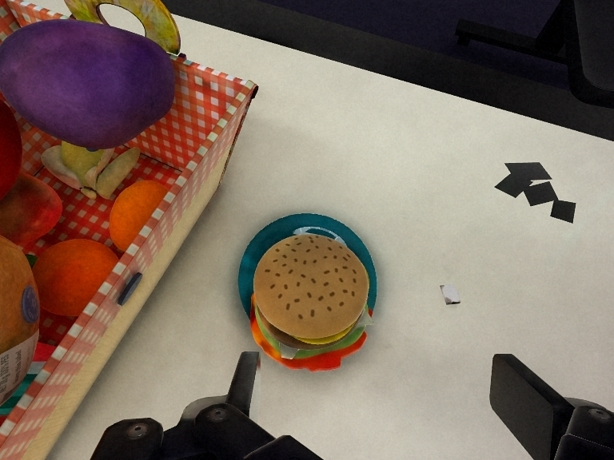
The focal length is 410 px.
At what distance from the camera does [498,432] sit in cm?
26.1

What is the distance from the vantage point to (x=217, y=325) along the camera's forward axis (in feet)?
0.922

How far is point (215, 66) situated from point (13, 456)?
32.7 cm

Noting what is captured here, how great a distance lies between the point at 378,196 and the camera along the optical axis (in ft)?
1.089

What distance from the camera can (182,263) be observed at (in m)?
0.299

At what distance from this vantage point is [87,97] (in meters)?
0.198

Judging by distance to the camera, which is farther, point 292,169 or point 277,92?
point 277,92

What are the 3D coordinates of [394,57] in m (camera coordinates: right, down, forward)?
(0.319, -0.632, 1.504)

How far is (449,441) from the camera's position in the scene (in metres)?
0.257

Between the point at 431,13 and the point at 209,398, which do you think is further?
the point at 431,13

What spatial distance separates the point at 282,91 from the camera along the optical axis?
14.78 inches

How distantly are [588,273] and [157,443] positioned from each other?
32.9 cm

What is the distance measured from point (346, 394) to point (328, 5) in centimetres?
166.3

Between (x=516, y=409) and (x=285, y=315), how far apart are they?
0.114 metres

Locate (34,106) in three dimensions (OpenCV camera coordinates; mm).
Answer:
(-129, -59, 195)

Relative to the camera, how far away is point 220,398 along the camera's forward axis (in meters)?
0.122
